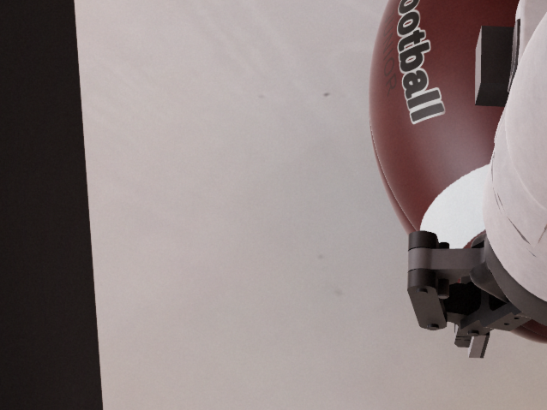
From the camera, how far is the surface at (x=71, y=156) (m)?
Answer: 1.02 metres
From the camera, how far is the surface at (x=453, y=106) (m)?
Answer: 1.45 metres
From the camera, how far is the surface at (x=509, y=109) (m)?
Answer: 1.21 metres
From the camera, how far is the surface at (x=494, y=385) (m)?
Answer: 1.56 metres
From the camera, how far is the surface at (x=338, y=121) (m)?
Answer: 1.67 metres
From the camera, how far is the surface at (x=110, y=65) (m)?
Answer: 1.69 metres
